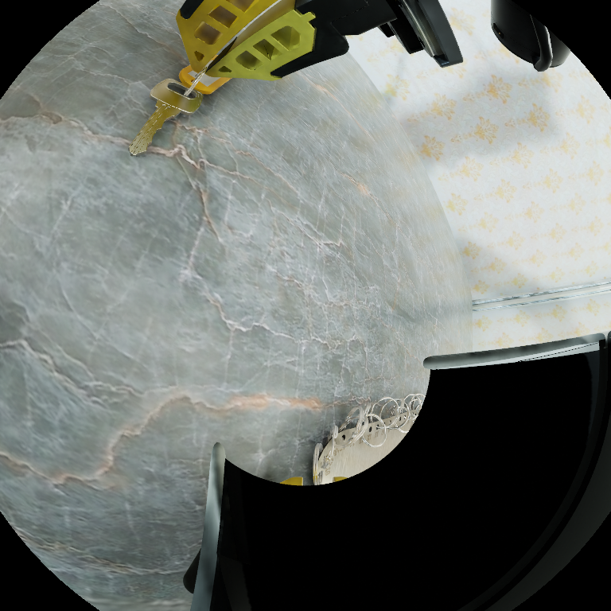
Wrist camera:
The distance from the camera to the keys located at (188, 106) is 0.08 meters.
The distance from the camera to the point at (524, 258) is 0.48 meters.
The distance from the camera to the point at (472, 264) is 0.57 meters.
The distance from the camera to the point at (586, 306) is 0.39 meters.
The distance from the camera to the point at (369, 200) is 0.20 meters.
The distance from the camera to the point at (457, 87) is 0.27 meters.
